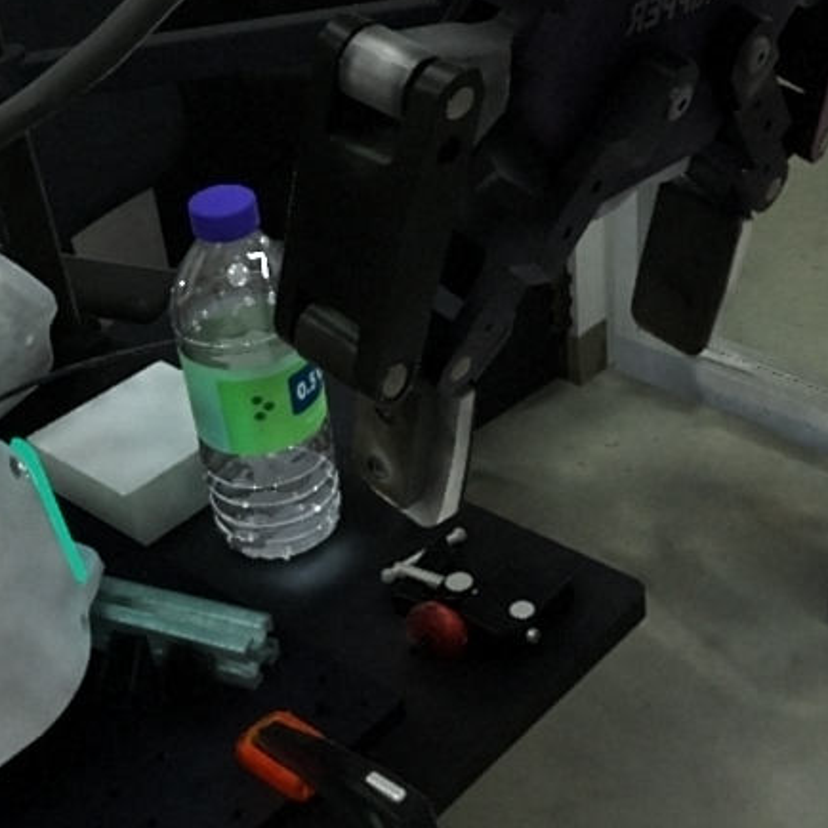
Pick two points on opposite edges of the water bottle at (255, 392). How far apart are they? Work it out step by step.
Real span ≈ 18.9 cm
Edges: (211, 186), (291, 554)
Span in pixels = √((291 - 211)² + (554 - 186)²) = 377 px
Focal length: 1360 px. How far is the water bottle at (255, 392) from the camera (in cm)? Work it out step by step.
Distance = focal length × real span / span in pixels = 1360 × 18.9 / 377 = 68.2 cm
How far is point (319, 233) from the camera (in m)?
0.219
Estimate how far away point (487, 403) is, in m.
2.165
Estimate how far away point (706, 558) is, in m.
1.895
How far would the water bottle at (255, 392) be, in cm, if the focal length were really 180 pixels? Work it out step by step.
Distance = focal length × real span / span in pixels = 180 × 18.9 / 377 = 9.0 cm
